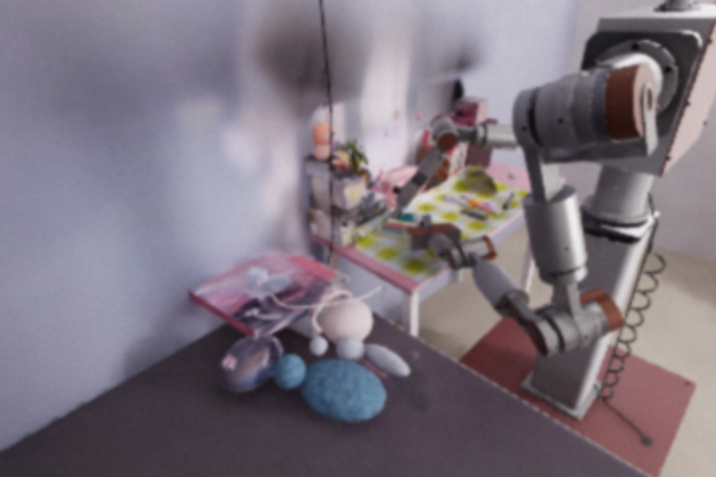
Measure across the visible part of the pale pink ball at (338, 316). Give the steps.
Physical size ≈ 13.3 cm
Edges: (321, 318), (371, 314)
Size in pixels = √((371 - 321)² + (318 - 314)²) = 50 px
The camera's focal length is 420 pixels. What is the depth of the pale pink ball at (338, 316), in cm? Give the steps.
Depth = focal length × physical size / size in pixels = 420 × 13.3 / 50 = 111.7 cm
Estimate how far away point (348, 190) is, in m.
1.240
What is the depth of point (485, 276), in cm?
91.4
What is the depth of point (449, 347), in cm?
189.3
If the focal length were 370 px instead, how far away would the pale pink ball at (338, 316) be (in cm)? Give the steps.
Depth = focal length × physical size / size in pixels = 370 × 13.3 / 50 = 98.4 cm
